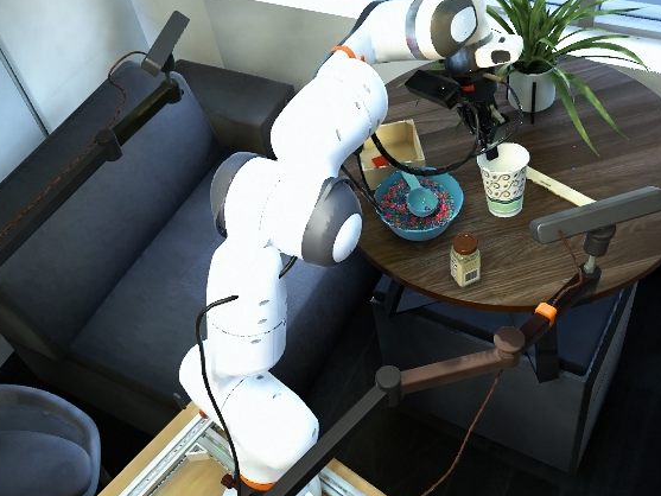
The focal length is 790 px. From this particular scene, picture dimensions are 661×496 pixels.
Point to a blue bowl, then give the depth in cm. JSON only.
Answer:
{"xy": [445, 180], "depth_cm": 160.2}

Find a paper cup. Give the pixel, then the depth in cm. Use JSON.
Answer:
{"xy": [509, 175], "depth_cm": 135.7}

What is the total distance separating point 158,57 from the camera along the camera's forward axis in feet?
4.483

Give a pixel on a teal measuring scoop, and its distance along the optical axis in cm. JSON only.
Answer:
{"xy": [421, 204], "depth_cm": 158.9}

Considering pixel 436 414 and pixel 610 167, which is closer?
pixel 610 167

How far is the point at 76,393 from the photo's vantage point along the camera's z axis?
2582 mm

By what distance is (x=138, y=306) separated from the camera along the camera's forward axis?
236.1cm

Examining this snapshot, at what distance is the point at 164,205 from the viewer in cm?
253.9

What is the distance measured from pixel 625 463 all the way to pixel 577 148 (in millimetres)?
1076

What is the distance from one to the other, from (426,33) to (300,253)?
0.407 metres

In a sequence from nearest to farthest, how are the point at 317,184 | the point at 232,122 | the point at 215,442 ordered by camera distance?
the point at 317,184 < the point at 215,442 < the point at 232,122

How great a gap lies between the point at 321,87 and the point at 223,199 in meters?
0.196

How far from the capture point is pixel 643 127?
1698 mm

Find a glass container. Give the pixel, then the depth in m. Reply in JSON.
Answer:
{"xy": [465, 271], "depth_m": 1.455}

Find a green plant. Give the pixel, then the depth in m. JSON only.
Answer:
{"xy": [525, 78], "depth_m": 1.679}

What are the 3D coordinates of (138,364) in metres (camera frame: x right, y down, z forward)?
(-0.541, 0.329, 2.236)

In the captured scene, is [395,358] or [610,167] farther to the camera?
[395,358]

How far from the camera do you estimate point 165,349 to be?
2.251m

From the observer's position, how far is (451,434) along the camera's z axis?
242.4 centimetres

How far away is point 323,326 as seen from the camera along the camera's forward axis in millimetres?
2486

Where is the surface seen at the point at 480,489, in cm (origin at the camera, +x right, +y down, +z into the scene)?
(43.2, 69.7, 230.6)

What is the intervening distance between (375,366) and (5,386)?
1.128 m

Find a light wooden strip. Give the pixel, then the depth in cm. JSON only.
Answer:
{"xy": [555, 185], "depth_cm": 162.0}
